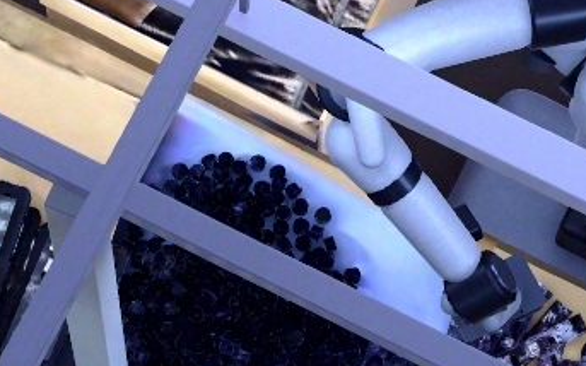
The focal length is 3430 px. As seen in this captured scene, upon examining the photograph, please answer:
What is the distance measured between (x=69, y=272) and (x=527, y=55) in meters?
0.894

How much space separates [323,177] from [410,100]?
0.936 meters

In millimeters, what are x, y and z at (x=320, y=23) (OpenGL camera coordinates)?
(26, 152, -3250)

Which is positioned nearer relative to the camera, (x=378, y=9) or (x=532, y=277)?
(x=532, y=277)

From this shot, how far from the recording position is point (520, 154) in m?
3.219

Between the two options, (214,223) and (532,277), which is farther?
(532,277)

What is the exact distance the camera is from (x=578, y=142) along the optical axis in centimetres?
390.0

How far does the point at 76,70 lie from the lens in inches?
164.82

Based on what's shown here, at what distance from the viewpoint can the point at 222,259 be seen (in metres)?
3.016

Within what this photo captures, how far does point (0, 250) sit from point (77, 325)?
0.607 metres

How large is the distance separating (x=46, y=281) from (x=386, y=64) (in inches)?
17.63

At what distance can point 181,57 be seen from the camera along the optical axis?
3.034 meters

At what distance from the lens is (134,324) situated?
4.103 meters

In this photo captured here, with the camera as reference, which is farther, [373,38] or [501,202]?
[501,202]

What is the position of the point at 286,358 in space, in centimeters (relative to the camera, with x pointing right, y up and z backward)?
(-0.8, -20.7, -404.7)

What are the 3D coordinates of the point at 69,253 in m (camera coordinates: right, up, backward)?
(-0.195, -0.062, -2.983)

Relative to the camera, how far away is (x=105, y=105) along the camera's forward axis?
417.1 centimetres

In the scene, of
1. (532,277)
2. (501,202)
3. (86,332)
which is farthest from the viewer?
(501,202)

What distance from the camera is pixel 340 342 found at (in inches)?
160.87

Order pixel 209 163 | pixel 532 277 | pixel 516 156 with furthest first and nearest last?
pixel 209 163, pixel 532 277, pixel 516 156

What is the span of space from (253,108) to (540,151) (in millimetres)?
977

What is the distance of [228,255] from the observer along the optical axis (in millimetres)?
3016

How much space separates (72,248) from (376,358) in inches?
45.36
